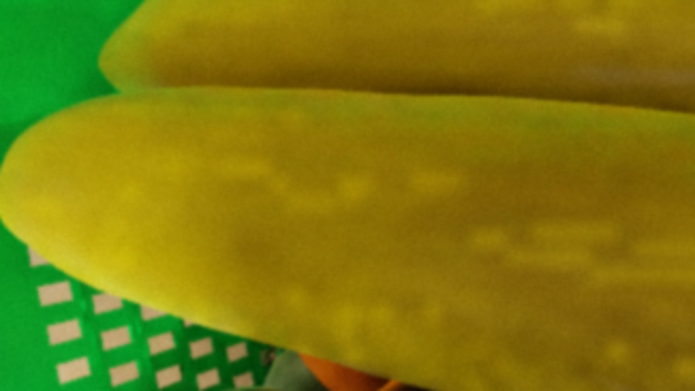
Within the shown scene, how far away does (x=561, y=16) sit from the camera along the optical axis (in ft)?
0.238

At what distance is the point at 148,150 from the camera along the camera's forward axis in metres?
0.084

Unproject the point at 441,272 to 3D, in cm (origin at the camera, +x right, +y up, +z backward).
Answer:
(0.8, -0.7, -5.7)

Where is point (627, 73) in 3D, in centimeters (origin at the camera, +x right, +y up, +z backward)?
(3.0, 1.3, -7.0)

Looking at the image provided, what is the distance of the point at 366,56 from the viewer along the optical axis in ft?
0.286

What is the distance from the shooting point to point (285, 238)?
0.068m

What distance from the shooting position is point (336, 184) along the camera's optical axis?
6.5 cm

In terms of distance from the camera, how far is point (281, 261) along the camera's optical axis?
2.66 inches

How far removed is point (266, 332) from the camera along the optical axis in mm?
75

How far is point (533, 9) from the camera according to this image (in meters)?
0.074

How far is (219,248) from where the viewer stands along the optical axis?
73mm
